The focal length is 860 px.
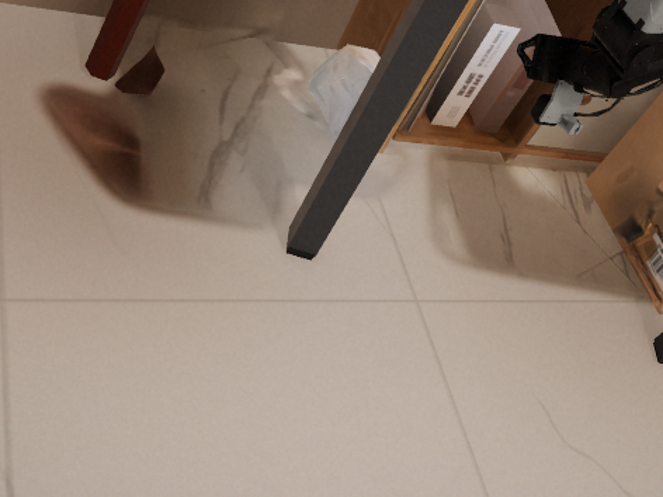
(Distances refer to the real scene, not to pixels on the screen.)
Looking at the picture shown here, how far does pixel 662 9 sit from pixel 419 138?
0.439 m

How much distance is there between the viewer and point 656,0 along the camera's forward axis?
3.457ft

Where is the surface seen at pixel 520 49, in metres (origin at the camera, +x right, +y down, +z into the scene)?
(0.292, -0.308, 1.324)

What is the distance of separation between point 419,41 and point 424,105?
1.528ft

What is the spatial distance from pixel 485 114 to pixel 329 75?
0.912 ft

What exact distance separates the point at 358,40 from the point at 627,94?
0.472 meters

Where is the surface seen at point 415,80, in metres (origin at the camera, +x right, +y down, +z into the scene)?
(0.094, -0.189, 0.965)

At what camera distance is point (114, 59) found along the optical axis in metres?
1.235

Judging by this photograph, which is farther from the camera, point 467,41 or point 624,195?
point 624,195

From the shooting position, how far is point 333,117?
1.388 metres

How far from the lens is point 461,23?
1209mm

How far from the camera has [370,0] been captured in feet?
4.691

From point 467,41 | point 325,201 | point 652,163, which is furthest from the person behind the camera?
point 652,163

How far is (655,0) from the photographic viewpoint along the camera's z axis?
1055mm

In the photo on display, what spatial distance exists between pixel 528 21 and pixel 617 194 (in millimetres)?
367

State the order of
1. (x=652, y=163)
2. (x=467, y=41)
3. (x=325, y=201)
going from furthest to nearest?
(x=652, y=163) > (x=467, y=41) > (x=325, y=201)

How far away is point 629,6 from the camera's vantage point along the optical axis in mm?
1086

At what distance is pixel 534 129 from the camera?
56.83 inches

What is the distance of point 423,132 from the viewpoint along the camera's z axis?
4.574 ft

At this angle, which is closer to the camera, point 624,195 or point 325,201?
point 325,201

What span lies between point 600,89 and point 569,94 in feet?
0.303

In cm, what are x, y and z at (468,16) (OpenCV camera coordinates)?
(19.3, -32.8, 120.8)

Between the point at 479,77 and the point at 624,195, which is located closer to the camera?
the point at 479,77
